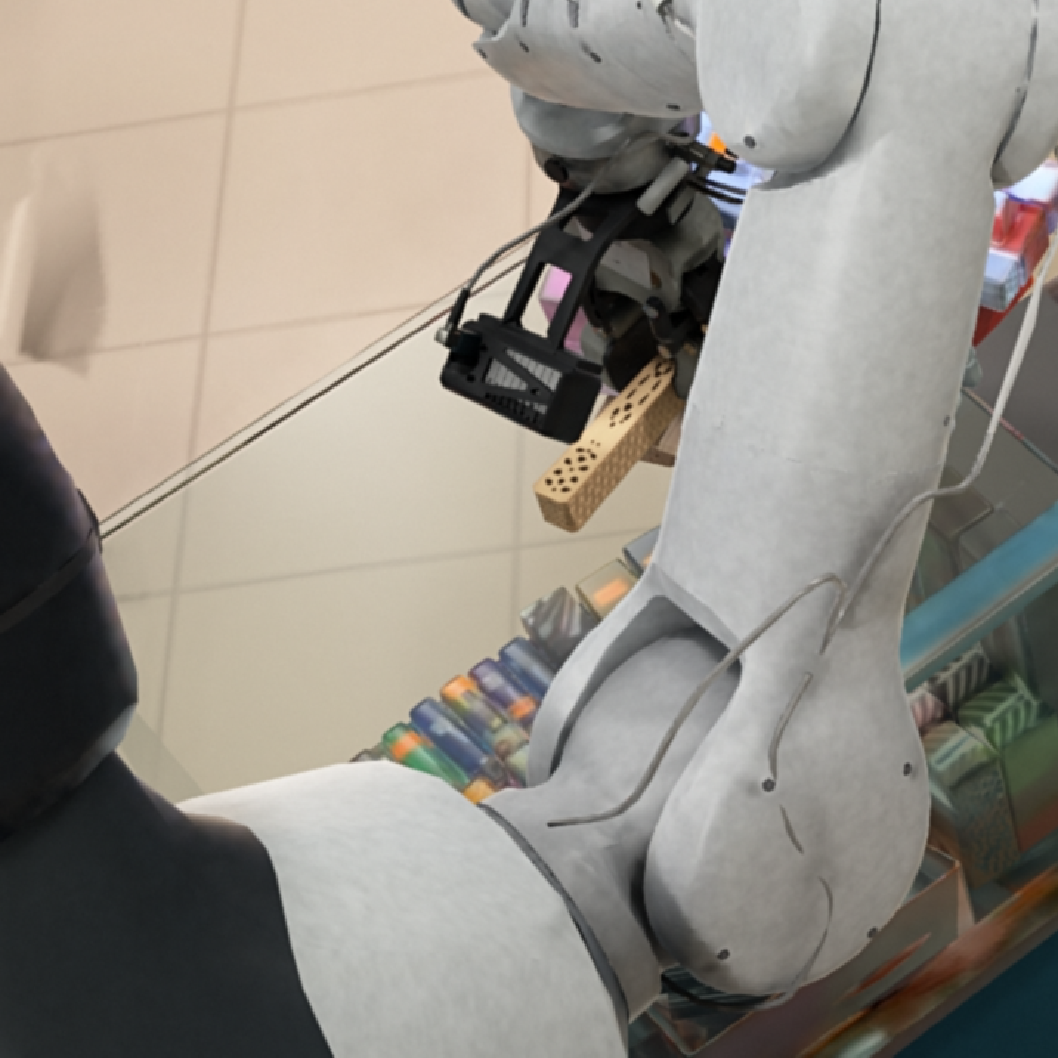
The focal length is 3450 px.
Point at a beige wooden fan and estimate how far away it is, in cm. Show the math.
Location: (557, 488)
Edges: (592, 424), (636, 462)
Size in pixels = sqrt((636 - 592)^2 + (462 - 424)^2) = 58 px
Physical size ≈ 2.8 cm
Distance = focal length * physical size / size in pixels = 3450 * 2.8 / 58 = 166.6 cm
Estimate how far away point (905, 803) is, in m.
1.240
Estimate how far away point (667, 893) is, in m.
1.209
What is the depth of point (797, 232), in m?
1.159
